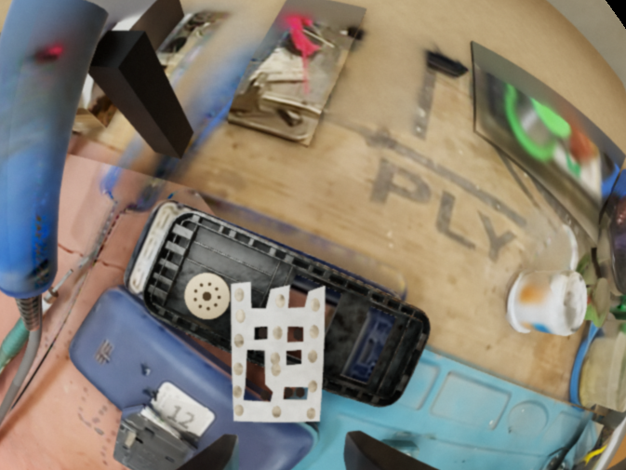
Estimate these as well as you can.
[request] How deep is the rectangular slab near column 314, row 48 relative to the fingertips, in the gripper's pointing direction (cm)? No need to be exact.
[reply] 5 centimeters
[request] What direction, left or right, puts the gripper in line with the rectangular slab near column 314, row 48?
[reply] right
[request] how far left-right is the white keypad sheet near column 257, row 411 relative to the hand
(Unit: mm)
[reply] left 11 millimeters
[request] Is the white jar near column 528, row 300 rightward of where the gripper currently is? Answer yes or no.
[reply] yes
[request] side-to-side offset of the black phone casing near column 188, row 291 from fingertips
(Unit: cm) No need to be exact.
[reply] left 4 centimeters
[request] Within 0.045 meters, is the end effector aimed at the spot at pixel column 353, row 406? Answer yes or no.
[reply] yes
